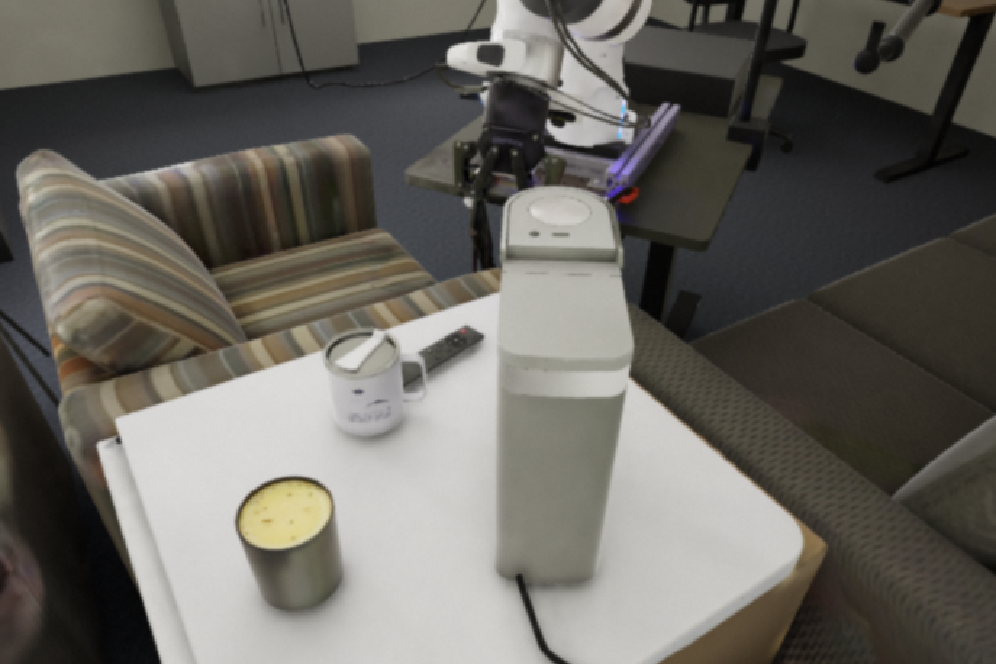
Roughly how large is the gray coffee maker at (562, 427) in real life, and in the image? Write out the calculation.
Real span: about 40.0 cm
Edges: (559, 584), (568, 187)
Span in pixels = sqrt((568 - 559)^2 + (584 - 187)^2) = 397 px
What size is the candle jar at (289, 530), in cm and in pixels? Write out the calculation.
Real span: about 12.8 cm
Edges: (273, 480), (315, 605)
Span in pixels = sqrt((315 - 273)^2 + (605 - 480)^2) = 132 px
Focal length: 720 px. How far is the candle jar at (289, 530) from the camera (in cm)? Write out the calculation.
Distance = focal length * real span / span in pixels = 720 * 12.8 / 132 = 69.8 cm
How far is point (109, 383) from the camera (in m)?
1.013
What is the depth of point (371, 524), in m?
0.783
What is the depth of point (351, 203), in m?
1.774
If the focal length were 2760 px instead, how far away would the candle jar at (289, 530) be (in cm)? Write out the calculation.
Distance = focal length * real span / span in pixels = 2760 * 12.8 / 132 = 267.6 cm
